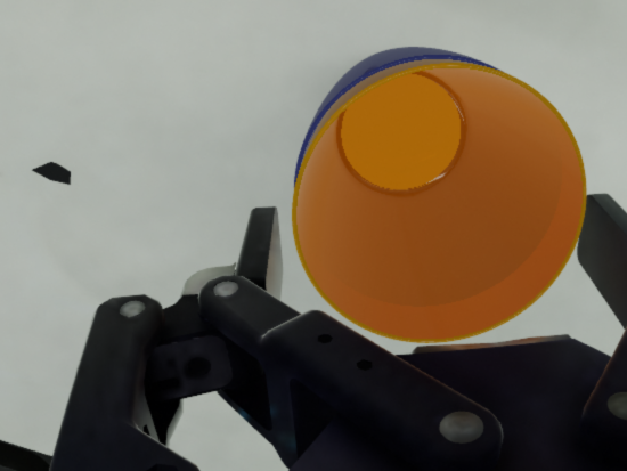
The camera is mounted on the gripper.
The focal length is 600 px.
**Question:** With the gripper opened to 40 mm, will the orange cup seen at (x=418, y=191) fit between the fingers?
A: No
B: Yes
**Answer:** A

